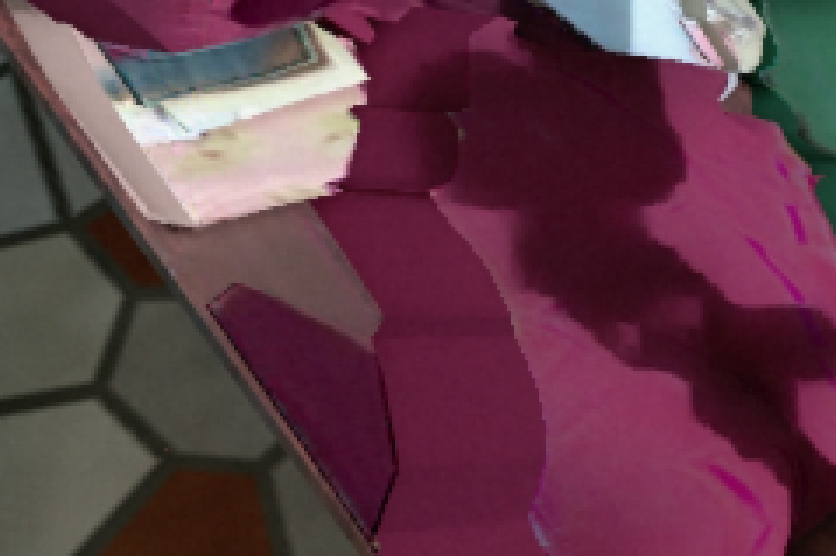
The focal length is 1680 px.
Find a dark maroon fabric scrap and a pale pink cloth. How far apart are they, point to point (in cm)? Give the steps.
Dark maroon fabric scrap: at (299, 344), depth ≈ 115.8 cm
Pale pink cloth: at (211, 194), depth ≈ 120.6 cm
Gap in the image plane ≈ 12.2 cm
Depth gap = 120.6 - 115.8 = 4.8 cm
Straight-line distance = sqrt(gap in the image plane^2 + depth gap^2) = sqrt(12.2^2 + 4.8^2) = 13.1 cm
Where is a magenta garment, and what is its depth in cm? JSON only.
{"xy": [669, 375], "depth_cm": 109.4}
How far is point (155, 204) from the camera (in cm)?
121.3
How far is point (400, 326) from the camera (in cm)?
116.3
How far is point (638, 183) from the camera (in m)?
1.19
